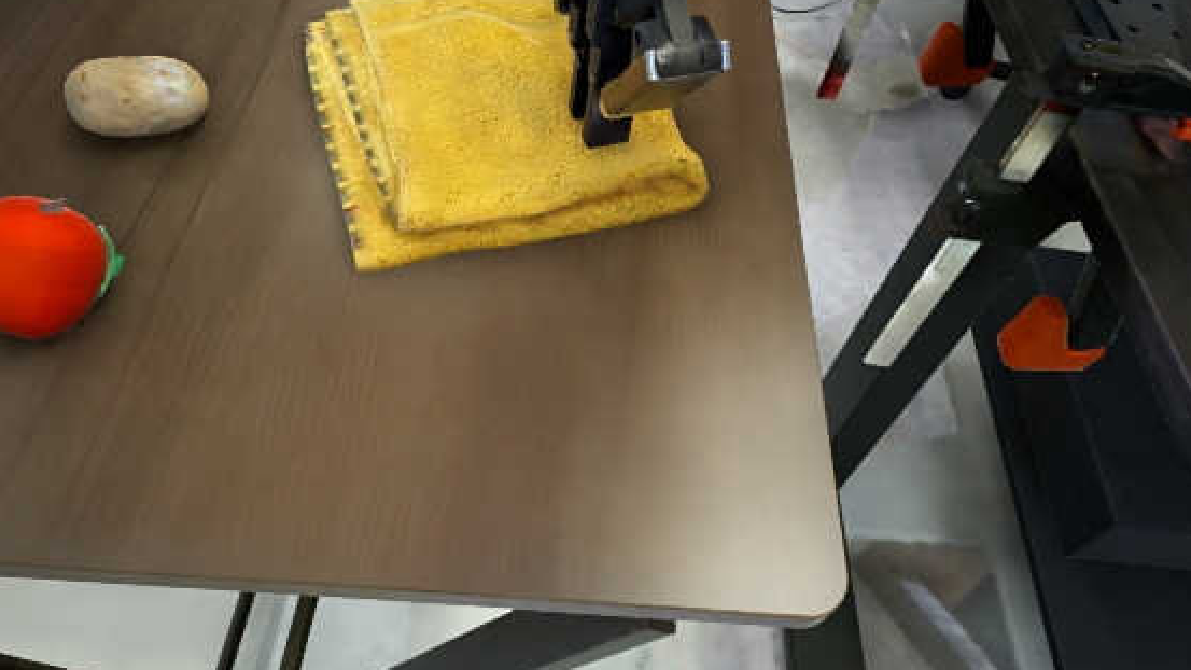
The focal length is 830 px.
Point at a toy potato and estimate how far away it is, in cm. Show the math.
Position in the image: (102, 102)
Edge pixels: (134, 58), (138, 135)
Apparent size = √((138 - 134)² + (135 - 58)²) = 77 px
Real size ≈ 3.5 cm
Distance = focal length × real size / apparent size = 830 × 3.5 / 77 = 37.7 cm
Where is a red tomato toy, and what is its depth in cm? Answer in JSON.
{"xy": [33, 270], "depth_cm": 30.2}
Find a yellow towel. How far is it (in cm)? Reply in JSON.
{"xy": [459, 113], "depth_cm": 41.6}
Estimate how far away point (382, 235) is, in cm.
37.3
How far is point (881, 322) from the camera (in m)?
0.760
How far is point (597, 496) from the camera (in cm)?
31.8
